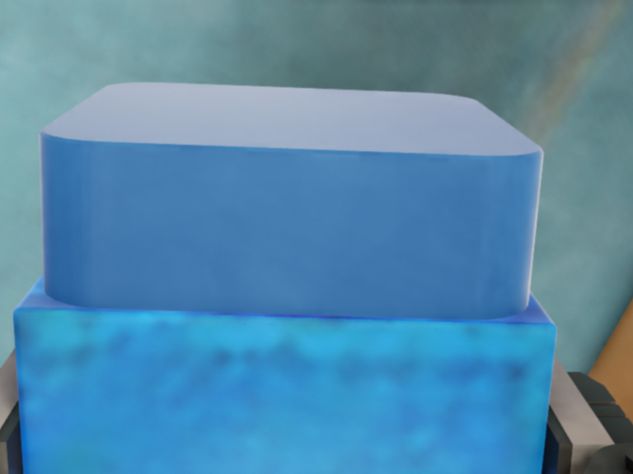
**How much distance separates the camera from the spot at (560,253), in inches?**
11.5

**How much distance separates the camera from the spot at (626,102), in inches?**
11.1

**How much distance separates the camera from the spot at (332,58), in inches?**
10.8

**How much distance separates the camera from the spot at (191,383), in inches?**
4.7

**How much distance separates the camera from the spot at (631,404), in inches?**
10.6

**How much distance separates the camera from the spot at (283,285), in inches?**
4.7

